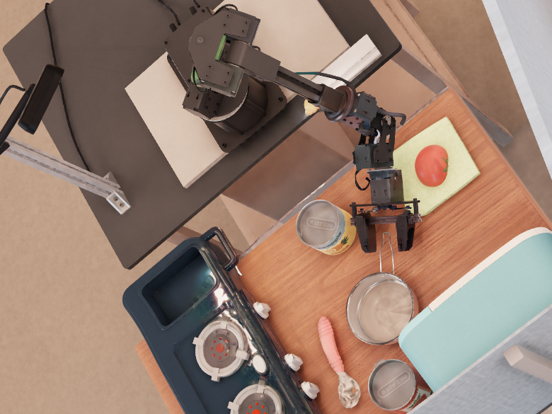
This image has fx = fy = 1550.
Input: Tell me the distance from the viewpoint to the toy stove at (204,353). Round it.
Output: 2.2 m
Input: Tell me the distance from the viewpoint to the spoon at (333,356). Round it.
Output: 2.1 m
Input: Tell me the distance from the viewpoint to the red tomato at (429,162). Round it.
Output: 2.1 m
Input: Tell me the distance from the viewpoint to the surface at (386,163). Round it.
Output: 2.0 m
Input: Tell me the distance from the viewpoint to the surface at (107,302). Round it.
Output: 3.2 m
